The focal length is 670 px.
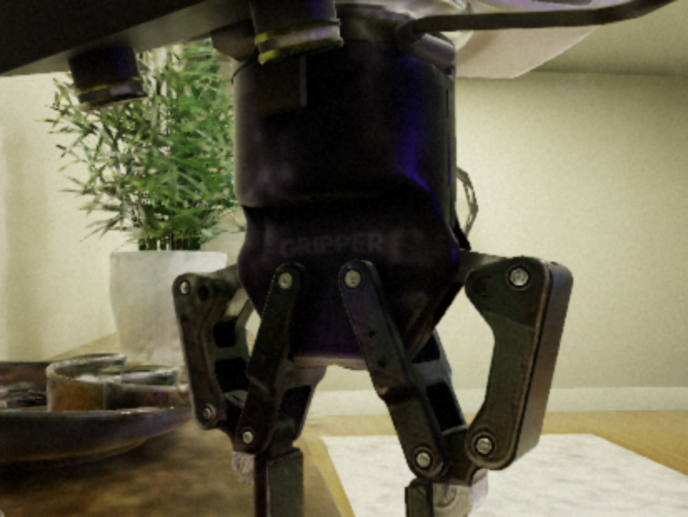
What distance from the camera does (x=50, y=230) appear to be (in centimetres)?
106.7

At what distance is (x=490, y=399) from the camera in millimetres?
185

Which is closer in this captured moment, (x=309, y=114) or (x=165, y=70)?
(x=309, y=114)

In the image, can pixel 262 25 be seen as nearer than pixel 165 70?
Yes

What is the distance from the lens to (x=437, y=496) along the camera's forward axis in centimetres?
19.7

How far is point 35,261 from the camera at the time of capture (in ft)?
3.221

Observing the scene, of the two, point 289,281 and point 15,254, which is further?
point 15,254

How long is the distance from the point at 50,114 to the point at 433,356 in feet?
3.374

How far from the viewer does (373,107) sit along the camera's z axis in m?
0.192

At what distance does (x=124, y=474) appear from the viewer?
39.9cm

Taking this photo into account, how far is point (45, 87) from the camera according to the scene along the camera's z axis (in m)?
1.042

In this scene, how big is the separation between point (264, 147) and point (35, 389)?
0.486 metres

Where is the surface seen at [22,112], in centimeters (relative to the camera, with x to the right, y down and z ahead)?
(-45.7, -20.8, 92.1)

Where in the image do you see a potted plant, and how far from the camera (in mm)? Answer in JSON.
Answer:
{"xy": [127, 274], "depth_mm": 877}

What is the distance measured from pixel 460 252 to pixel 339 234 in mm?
39

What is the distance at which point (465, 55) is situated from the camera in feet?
0.831

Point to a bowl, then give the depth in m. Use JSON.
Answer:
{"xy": [129, 411], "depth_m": 0.390}

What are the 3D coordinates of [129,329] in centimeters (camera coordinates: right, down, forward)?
(-29.2, 9.6, 88.2)

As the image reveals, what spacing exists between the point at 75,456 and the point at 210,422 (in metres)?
0.223
